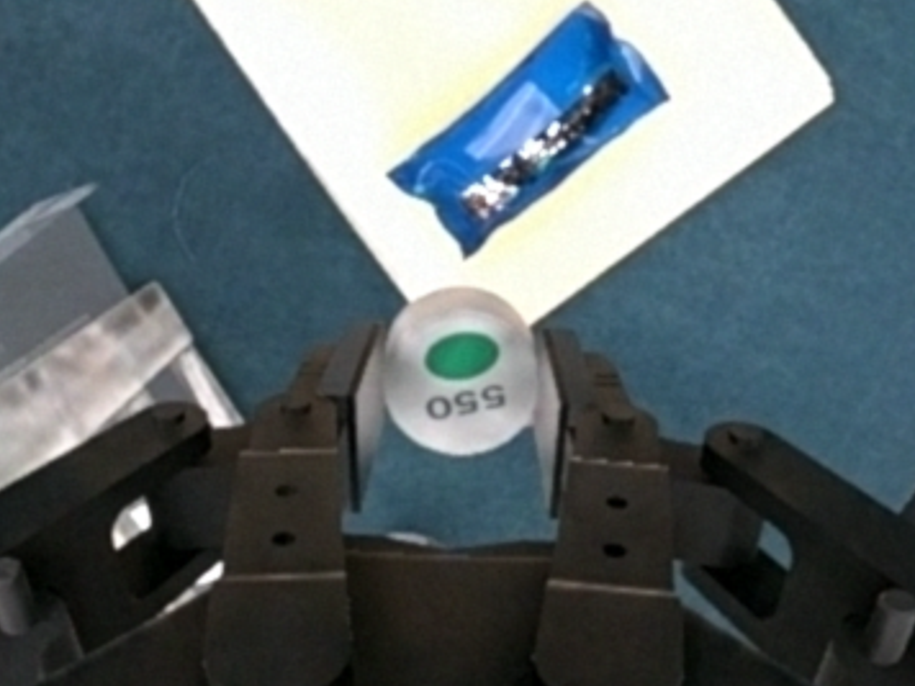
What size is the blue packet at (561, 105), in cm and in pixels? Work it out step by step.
Actual size ≈ 12.0 cm
Edge pixels: (437, 215), (631, 45)
Size in the image = √((631 − 437)² + (215 − 45)²) = 258 px
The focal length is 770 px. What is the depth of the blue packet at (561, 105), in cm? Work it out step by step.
Depth = focal length × actual size / size in the image = 770 × 12.0 / 258 = 35.8 cm
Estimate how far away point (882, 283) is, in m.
0.384
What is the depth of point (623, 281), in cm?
38.3
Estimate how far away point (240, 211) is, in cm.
37.2
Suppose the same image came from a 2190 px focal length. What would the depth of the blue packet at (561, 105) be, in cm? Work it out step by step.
Depth = focal length × actual size / size in the image = 2190 × 12.0 / 258 = 101.9 cm
